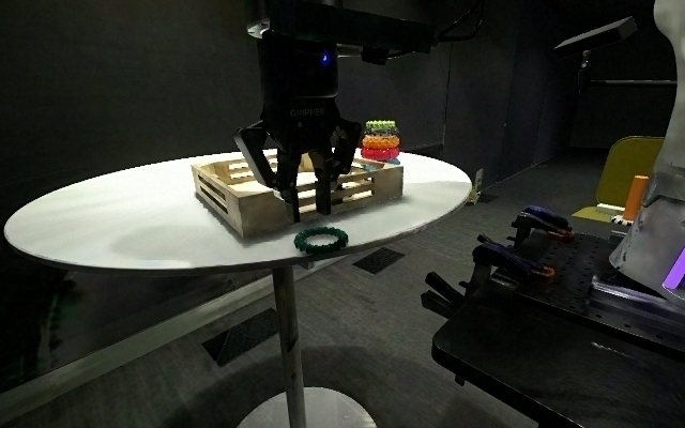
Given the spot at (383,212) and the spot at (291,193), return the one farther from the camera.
spot at (383,212)

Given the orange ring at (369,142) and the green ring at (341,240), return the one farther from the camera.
orange ring

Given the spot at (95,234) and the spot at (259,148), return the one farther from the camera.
spot at (95,234)

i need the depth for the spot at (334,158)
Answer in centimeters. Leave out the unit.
35.6

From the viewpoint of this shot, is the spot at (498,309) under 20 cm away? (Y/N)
N

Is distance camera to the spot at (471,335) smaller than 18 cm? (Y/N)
N

